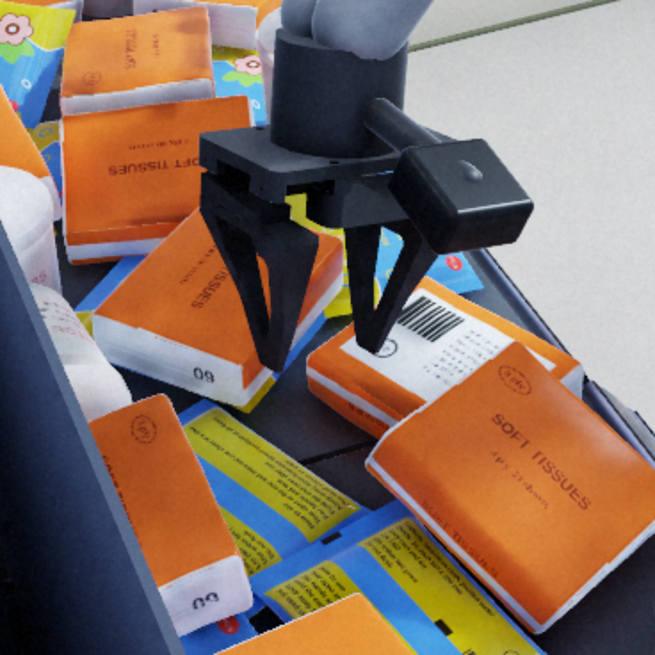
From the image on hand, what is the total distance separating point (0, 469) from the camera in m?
0.724

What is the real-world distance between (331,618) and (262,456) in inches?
5.50

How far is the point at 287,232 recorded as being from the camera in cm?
74.7

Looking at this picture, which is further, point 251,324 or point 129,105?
point 129,105

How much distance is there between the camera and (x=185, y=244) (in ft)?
3.115

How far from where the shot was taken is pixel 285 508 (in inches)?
33.43

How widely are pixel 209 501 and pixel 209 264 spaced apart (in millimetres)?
184

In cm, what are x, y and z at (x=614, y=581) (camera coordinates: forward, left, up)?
(82.8, -13.1, -11.6)

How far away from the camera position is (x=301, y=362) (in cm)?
95.1

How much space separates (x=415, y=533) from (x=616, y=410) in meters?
0.144

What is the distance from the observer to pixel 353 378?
89.2 cm

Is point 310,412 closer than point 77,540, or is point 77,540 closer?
point 77,540

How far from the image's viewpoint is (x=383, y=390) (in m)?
0.885

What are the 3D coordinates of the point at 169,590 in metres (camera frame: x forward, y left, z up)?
(0.762, 0.067, -0.112)

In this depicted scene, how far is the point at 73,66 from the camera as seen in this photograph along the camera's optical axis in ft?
3.555

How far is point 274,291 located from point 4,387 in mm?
186

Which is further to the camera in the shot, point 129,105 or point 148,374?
point 129,105

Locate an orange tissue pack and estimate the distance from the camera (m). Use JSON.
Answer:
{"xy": [534, 547], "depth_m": 0.791}
